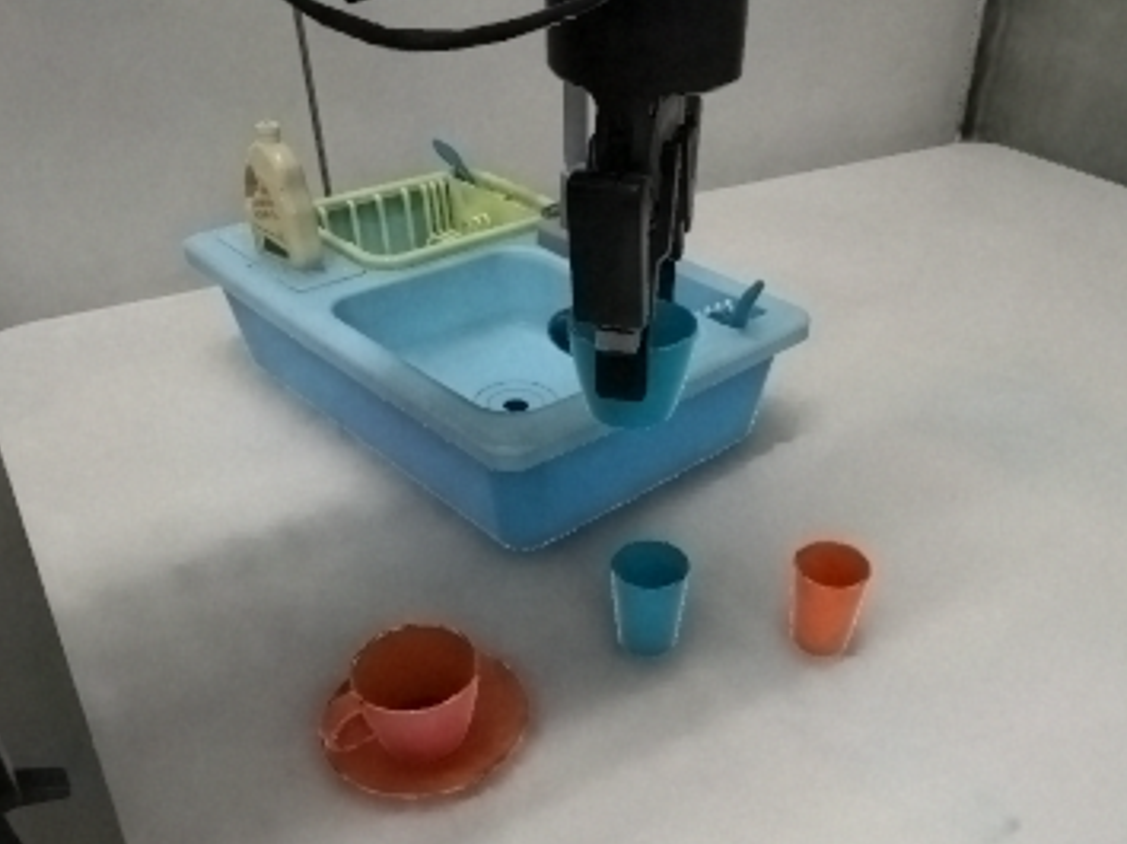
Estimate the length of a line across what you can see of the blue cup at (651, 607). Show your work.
Actual size ~ 6.1 cm
Edge pixels: (651, 542), (651, 656)
Size in pixels = 656 - 542 = 114 px
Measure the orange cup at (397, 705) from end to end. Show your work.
Actual size ~ 6.2 cm
Edge pixels: (390, 754), (411, 624)
Size in pixels = sqrt((411 - 390)**2 + (754 - 624)**2) = 132 px
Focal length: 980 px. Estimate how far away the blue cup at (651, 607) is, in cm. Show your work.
Depth = focal length * actual size / size in pixels = 980 * 6.1 / 114 = 52.4 cm
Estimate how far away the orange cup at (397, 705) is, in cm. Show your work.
Depth = focal length * actual size / size in pixels = 980 * 6.2 / 132 = 46.0 cm
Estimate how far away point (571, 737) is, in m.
0.483
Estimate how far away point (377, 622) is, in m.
0.544
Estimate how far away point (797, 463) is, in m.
0.688
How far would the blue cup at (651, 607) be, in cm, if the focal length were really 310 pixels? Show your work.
Depth = focal length * actual size / size in pixels = 310 * 6.1 / 114 = 16.6 cm
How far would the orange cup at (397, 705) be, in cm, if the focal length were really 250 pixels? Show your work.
Depth = focal length * actual size / size in pixels = 250 * 6.2 / 132 = 11.7 cm
